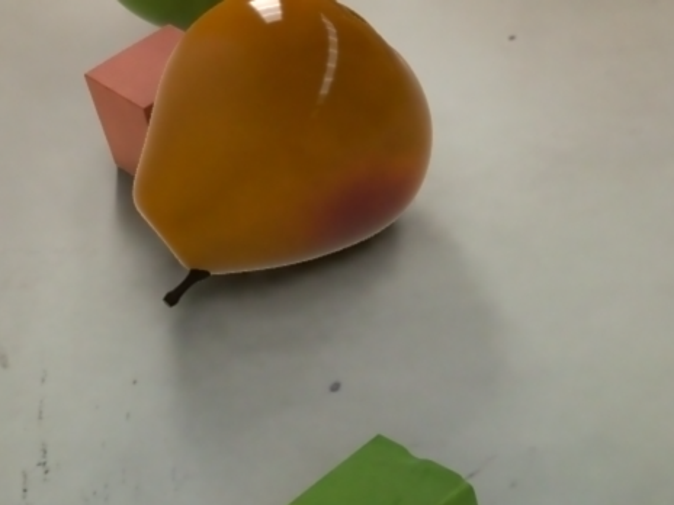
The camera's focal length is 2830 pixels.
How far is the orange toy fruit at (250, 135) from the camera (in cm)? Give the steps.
Actual size ≈ 8.7 cm
Opposite edges: (135, 175), (418, 78)
Size in pixels = √((418 − 135)² + (175 − 78)²) = 299 px
Distance = focal length × actual size ÷ size in pixels = 2830 × 8.7 ÷ 299 = 82.3 cm
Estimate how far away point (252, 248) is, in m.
0.825
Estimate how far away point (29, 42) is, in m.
0.987
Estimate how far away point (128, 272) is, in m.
0.869
